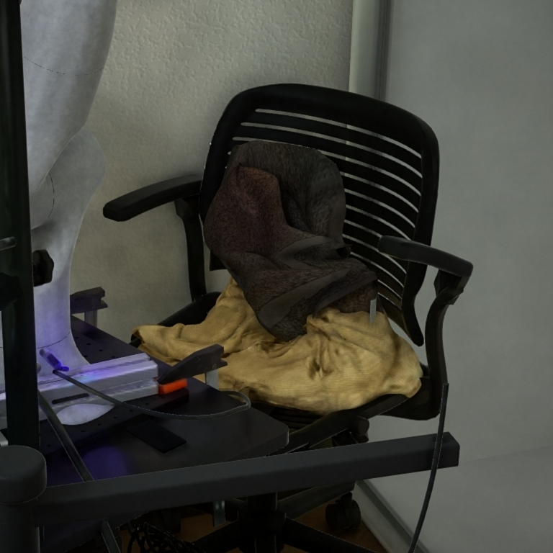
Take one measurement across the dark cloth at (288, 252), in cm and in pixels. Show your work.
True size ≈ 30.3 cm
Edge pixels: (249, 141), (310, 314)
Apparent size = √((310 − 249)² + (314 − 141)²) = 183 px
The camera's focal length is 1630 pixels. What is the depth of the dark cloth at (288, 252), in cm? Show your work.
Distance = focal length × true size ÷ apparent size = 1630 × 30.3 ÷ 183 = 269.9 cm
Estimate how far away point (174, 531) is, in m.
3.08
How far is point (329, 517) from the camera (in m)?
3.13
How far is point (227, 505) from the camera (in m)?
2.90
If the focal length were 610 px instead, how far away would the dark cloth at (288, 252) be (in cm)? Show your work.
Distance = focal length × true size ÷ apparent size = 610 × 30.3 ÷ 183 = 101.0 cm
